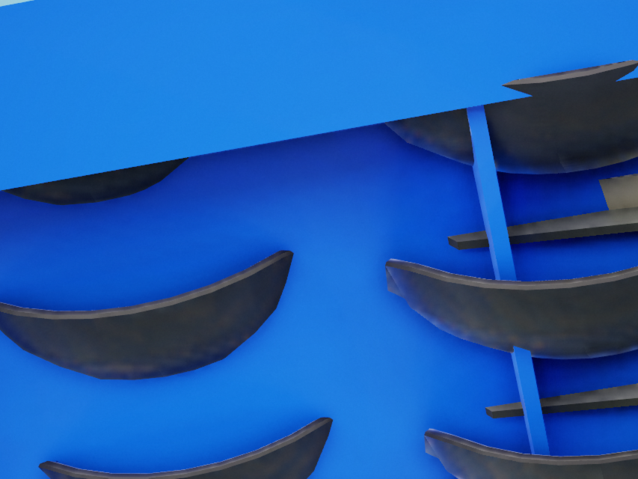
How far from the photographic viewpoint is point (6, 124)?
326mm

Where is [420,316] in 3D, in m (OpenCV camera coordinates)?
(0.016, 0.012, 0.373)

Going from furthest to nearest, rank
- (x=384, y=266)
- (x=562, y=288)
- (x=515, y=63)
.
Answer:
(x=384, y=266)
(x=562, y=288)
(x=515, y=63)

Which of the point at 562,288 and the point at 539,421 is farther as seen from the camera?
the point at 539,421

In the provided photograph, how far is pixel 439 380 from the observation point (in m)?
0.381

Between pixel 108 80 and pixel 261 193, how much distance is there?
4.4 cm

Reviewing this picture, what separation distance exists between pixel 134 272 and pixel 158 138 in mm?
44

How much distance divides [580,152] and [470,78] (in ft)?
0.079

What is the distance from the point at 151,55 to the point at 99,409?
3.33 inches

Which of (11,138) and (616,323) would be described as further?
(616,323)

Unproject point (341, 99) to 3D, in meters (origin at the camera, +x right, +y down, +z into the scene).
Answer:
(0.003, -0.020, 0.324)

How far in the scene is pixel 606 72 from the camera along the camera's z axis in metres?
0.321

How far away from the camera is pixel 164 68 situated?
32.1cm

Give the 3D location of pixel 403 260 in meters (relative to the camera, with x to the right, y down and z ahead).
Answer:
(0.013, 0.003, 0.366)

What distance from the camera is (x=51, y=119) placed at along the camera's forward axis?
32.6 centimetres

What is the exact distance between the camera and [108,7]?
315 millimetres

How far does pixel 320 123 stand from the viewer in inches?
12.85

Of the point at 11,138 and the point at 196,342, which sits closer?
the point at 11,138

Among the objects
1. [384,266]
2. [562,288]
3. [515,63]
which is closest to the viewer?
[515,63]

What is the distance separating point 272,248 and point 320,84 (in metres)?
0.048

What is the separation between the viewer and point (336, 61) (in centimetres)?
32.0

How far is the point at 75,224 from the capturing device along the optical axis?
0.361 meters

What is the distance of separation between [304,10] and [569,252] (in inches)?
2.87
